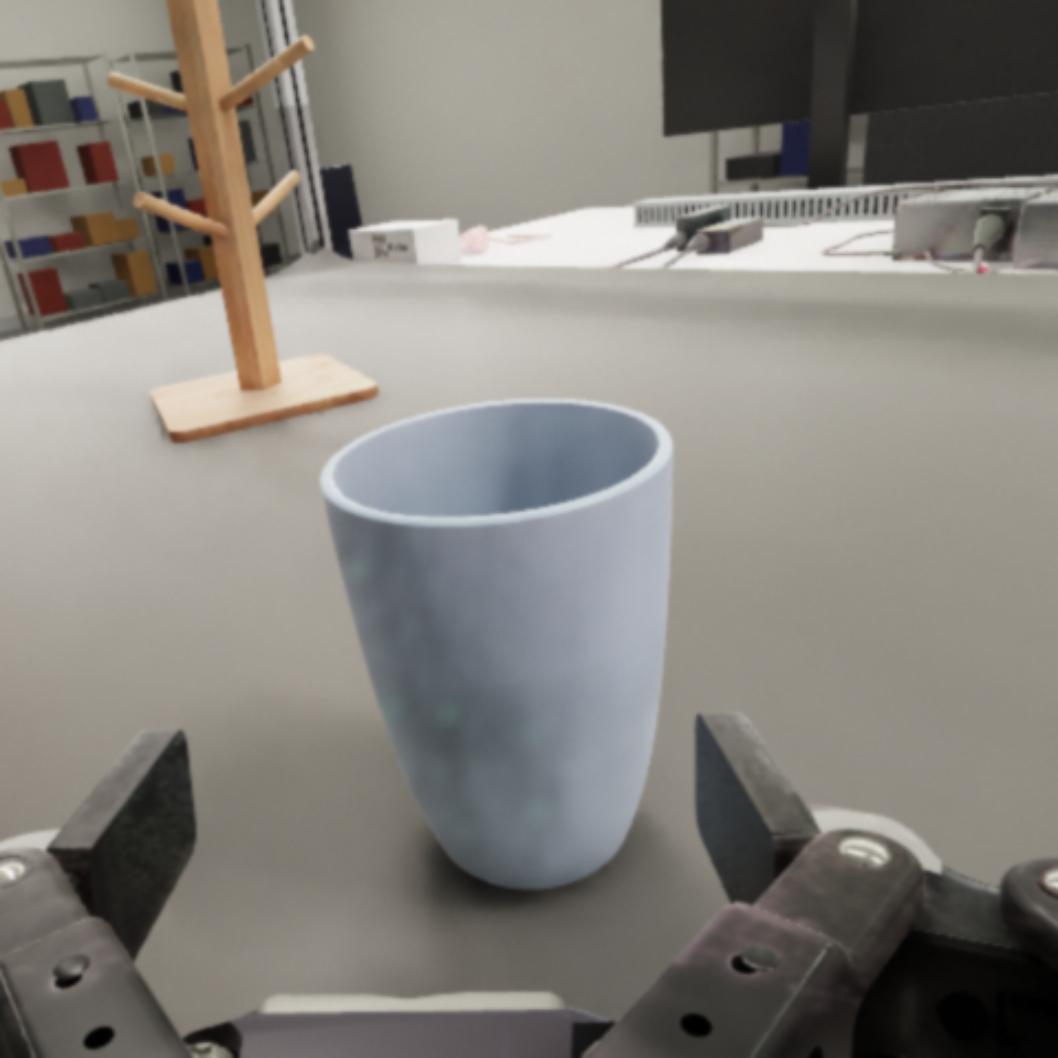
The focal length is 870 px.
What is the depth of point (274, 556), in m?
0.417
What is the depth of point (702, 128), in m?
1.450
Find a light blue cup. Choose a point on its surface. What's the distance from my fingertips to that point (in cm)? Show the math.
Where the fingertips would meet: pixel (447, 746), depth ~ 15.9 cm
Light blue cup: pixel (530, 673), depth ~ 17.3 cm
Forward = object depth - fingertip depth = 17.3 - 15.9 = 1.4 cm
Right of the fingertips ~ 1.7 cm
Down from the fingertips ~ -1.1 cm
Distance = sqrt(forward**2 + right**2 + down**2) = sqrt(1.4**2 + 1.7**2 + (-1.1)**2) = 2.5 cm
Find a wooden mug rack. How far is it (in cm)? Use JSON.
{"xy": [228, 206], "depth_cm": 62.9}
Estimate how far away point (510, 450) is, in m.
0.230
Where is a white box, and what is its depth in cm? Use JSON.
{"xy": [393, 245], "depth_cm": 134.5}
